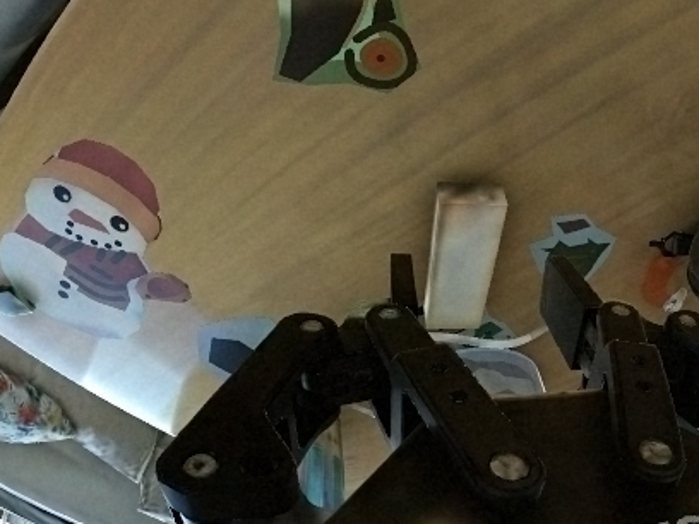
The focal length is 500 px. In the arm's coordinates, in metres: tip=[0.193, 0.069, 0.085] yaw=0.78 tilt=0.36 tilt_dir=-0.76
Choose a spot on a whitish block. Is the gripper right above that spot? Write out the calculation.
Whitish block: pixel (449, 298)
Spot straight below the gripper: (465, 221)
Offset right in the picture ≈ -0.002 m
Offset up in the picture ≈ -0.045 m
Picture right, in the arm's axes = (cos(yaw), sin(yaw)) = (cos(0.78), sin(0.78)) = (0.711, 0.703)
Picture up, in the arm's axes = (-sin(yaw), cos(yaw)) = (-0.703, 0.711)
Move = offset right × picture right + offset up × picture up = -0.002 × (0.711, 0.703) + (-0.045) × (-0.703, 0.711) = (0.030, -0.033) m
New position = tip + move = (0.193, 0.069) + (0.030, -0.033) = (0.223, 0.036) m
Length of the move = √(0.030² + (-0.033)²) = 0.045 m
Lined up (within 0.02 m)? 0.045 ≥ 0.02, so no
